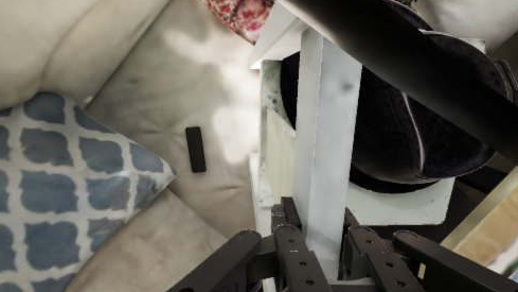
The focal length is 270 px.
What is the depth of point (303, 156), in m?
0.133
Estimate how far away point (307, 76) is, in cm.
12.5
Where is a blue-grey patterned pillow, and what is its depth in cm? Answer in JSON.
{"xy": [55, 177], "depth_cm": 48.0}
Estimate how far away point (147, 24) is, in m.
0.618
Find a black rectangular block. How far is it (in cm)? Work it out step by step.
Position in the image: (192, 135)
Edges: (192, 126), (199, 173)
Span in pixels = sqrt((199 - 192)**2 + (173 - 126)**2) = 48 px
Physical span ~ 12.2 cm
Depth = focal length * physical span / span in pixels = 270 * 12.2 / 48 = 68.6 cm
